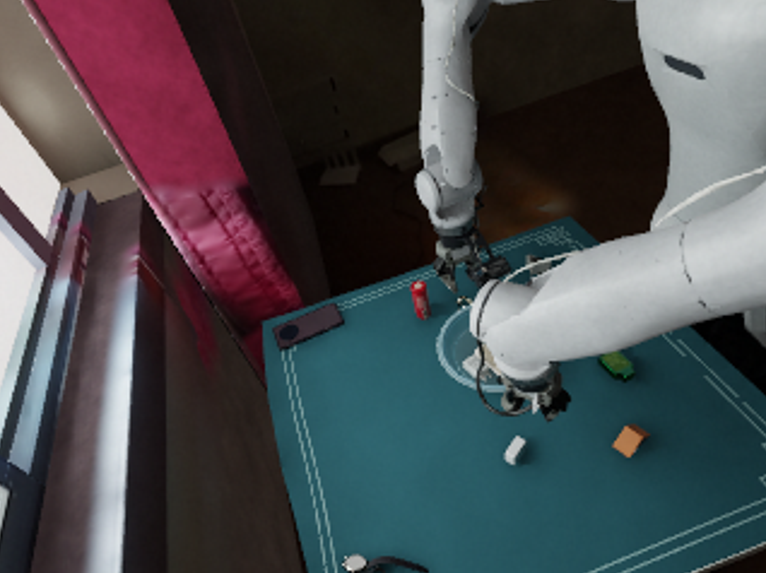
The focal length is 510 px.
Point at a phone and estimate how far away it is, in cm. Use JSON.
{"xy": [323, 323], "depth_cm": 115.2}
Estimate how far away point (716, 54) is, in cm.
57.0
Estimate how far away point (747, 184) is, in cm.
70.2
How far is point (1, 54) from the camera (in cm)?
117.4
